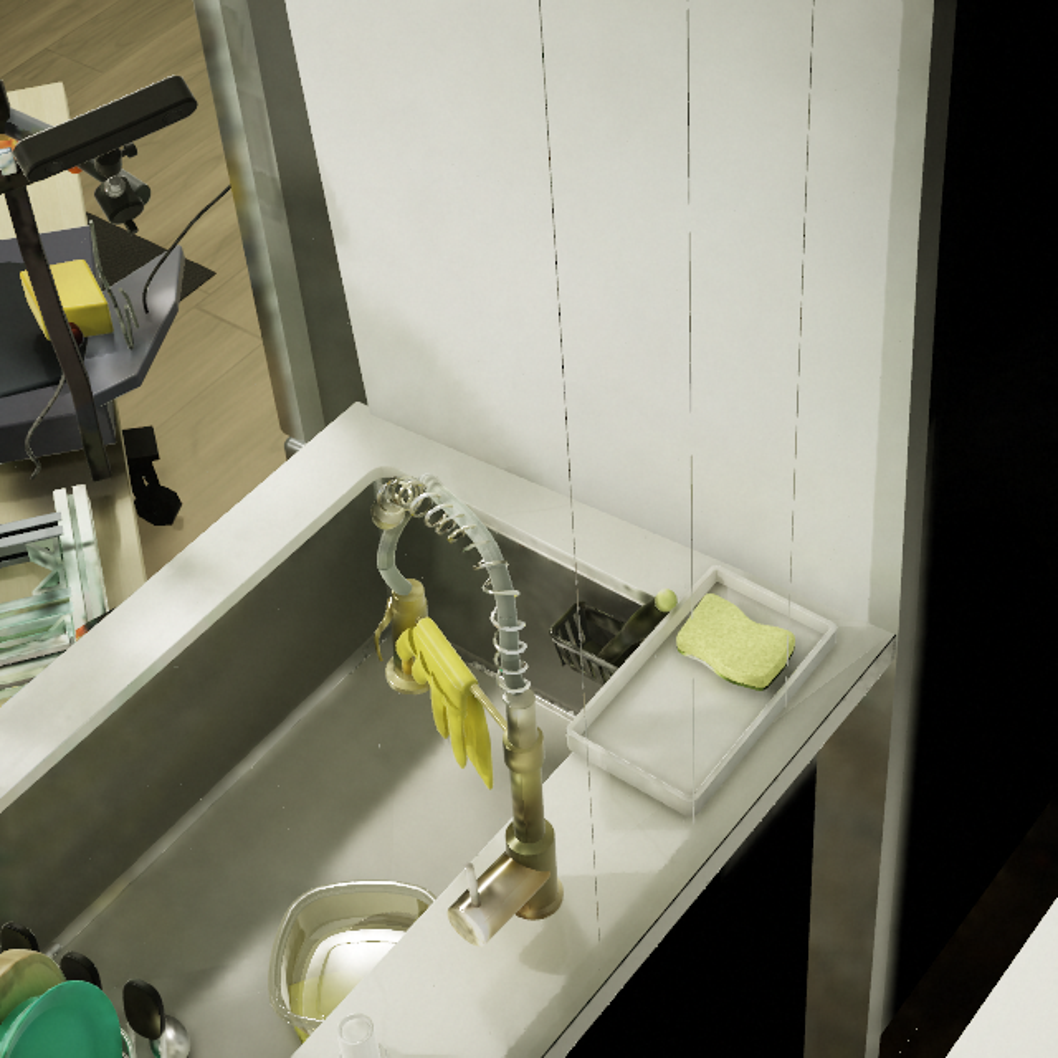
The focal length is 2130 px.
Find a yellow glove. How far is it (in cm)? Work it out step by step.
Position in the image: (433, 648)
Edge pixels: (416, 626), (492, 772)
Size in pixels = sqrt((492 - 416)^2 + (772 - 626)^2) = 165 px
True size ≈ 14.5 cm
Distance = focal length * true size / size in pixels = 2130 * 14.5 / 165 = 187.2 cm
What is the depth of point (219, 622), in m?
2.147
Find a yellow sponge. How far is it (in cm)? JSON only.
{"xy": [703, 635], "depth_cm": 201.3}
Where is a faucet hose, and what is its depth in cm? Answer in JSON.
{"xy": [433, 486], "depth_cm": 165.3}
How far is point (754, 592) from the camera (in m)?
2.068
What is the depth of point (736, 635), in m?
2.010
